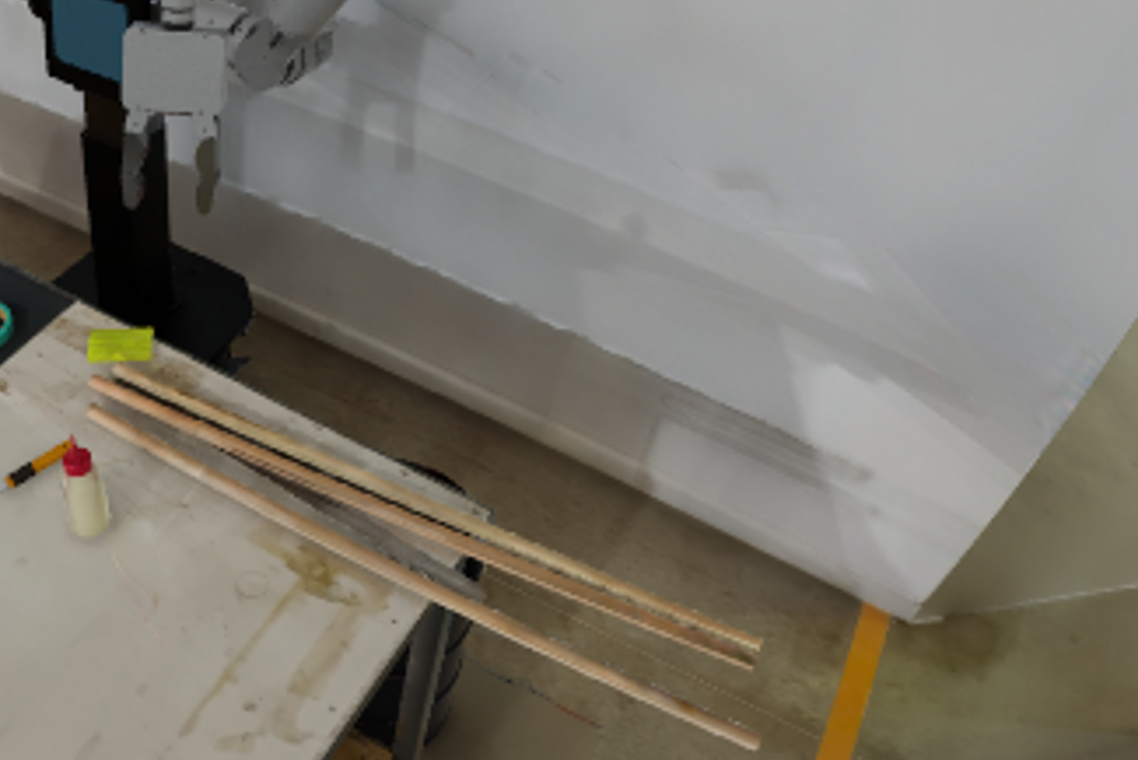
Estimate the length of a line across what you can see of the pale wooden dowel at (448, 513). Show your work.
Real span ≈ 94.3 cm
Edges: (112, 368), (759, 648)
Span in pixels = √((759 − 112)² + (648 − 368)²) = 705 px
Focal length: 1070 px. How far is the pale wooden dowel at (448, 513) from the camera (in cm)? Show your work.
Distance from the camera = focal length × real span ÷ span in pixels = 1070 × 94.3 ÷ 705 = 143.1 cm
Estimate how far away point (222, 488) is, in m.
1.306
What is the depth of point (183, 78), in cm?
140.5
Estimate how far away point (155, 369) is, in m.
1.428
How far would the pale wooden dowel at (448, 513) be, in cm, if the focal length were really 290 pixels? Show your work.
Distance from the camera = focal length × real span ÷ span in pixels = 290 × 94.3 ÷ 705 = 38.8 cm
